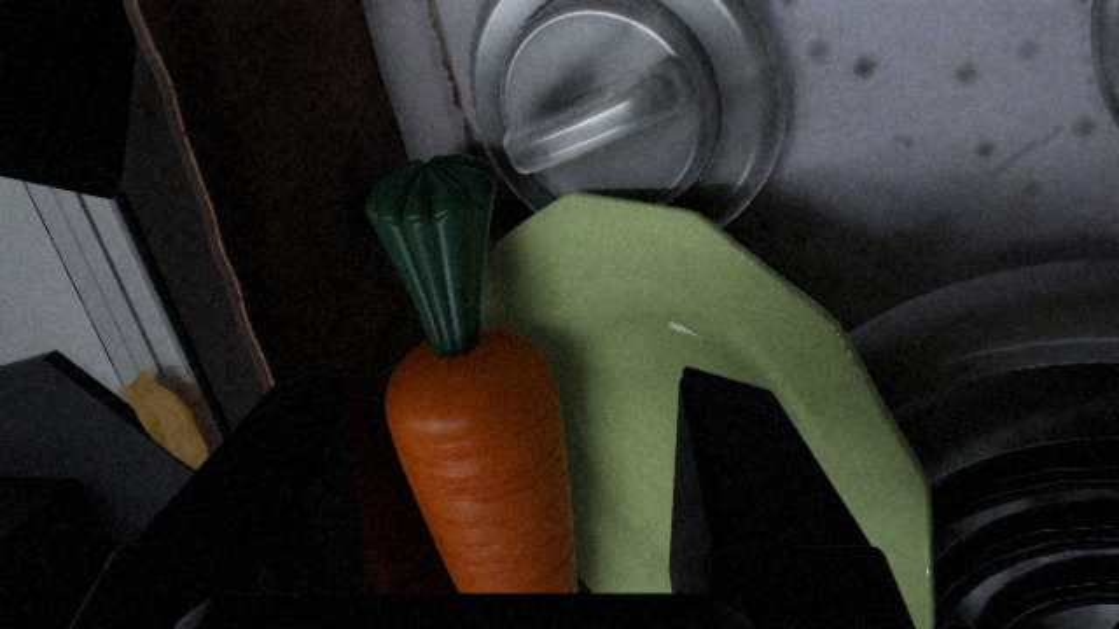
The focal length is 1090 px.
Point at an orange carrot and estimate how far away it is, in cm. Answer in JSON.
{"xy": [469, 430], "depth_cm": 17.3}
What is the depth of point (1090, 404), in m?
0.157
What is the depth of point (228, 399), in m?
0.229
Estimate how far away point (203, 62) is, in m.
0.155
